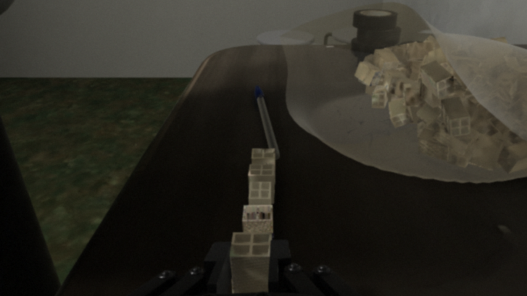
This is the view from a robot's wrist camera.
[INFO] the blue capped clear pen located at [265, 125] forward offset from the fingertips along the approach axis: 0.190m.
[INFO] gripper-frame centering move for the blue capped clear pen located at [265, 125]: 0.001m left, 0.048m up.
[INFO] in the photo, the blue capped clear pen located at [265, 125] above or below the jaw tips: Above.
